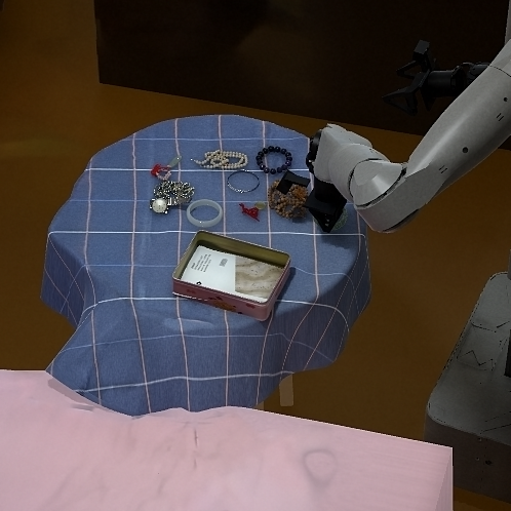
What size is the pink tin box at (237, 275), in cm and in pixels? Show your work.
Real span ≈ 21.3 cm
Edges: (180, 259), (282, 289)
Apparent span = √((282 − 180)² + (289 − 259)²) = 106 px
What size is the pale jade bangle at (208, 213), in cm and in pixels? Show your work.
Real span ≈ 7.5 cm
Edges: (185, 213), (222, 213)
Apparent span = 222 − 185 = 37 px
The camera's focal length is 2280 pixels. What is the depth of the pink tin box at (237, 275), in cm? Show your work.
Depth = focal length × real span ÷ apparent span = 2280 × 21.3 ÷ 106 = 458.2 cm
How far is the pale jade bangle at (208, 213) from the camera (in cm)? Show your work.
Depth = focal length × real span ÷ apparent span = 2280 × 7.5 ÷ 37 = 462.2 cm
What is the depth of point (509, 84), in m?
4.00
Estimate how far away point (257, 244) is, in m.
4.57
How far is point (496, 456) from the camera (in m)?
4.87
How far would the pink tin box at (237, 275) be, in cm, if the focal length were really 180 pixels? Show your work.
Depth = focal length × real span ÷ apparent span = 180 × 21.3 ÷ 106 = 36.2 cm
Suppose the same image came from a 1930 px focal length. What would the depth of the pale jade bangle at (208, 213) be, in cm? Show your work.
Depth = focal length × real span ÷ apparent span = 1930 × 7.5 ÷ 37 = 391.2 cm
